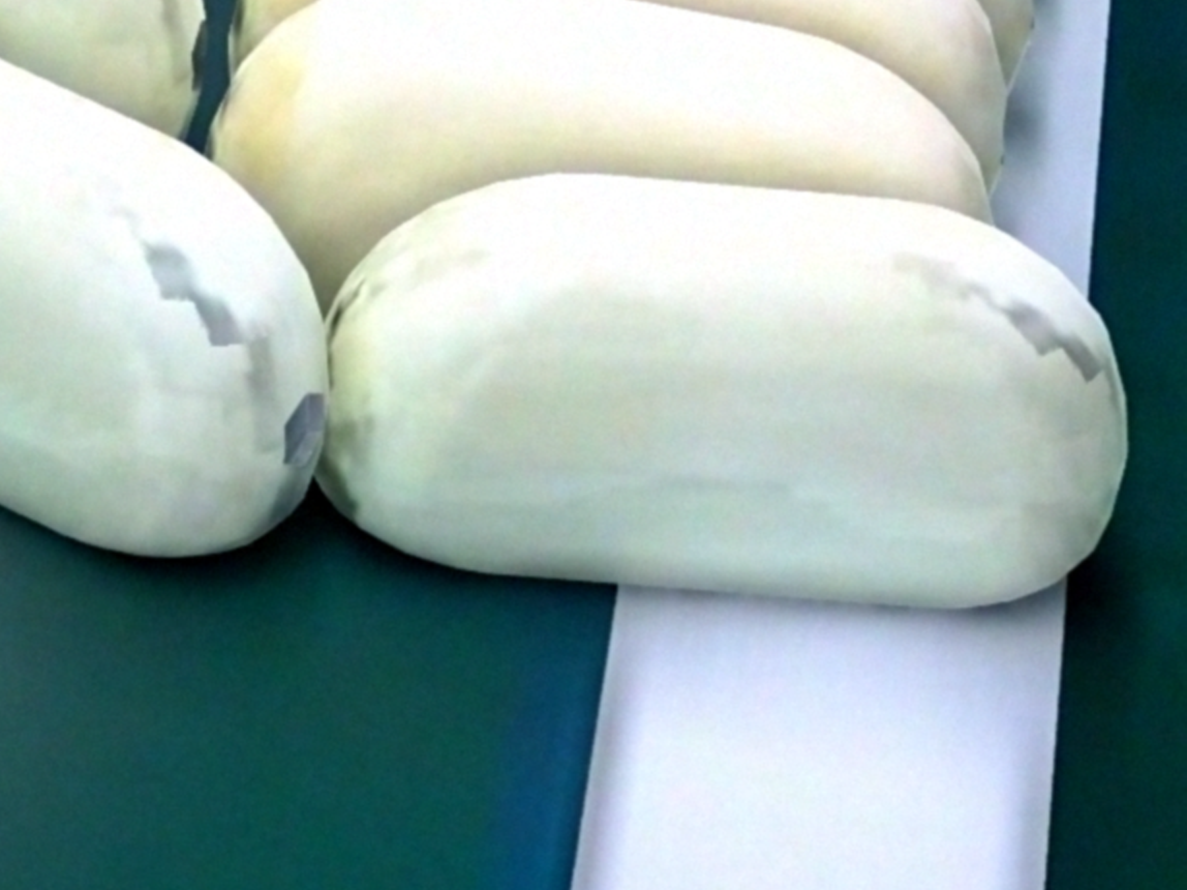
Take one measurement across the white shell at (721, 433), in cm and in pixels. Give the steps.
Physical size ≈ 4.7 cm
Edges: (709, 589), (741, 186)
Size in the image = √((741 − 709)² + (589 − 186)²) = 404 px
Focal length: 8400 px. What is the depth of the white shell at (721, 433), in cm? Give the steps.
Distance = focal length × physical size / size in the image = 8400 × 4.7 / 404 = 97.7 cm
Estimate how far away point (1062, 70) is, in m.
1.074
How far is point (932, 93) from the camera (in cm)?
101.0
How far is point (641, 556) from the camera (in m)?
0.963
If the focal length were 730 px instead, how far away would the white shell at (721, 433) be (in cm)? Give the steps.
Distance = focal length × physical size / size in the image = 730 × 4.7 / 404 = 8.5 cm
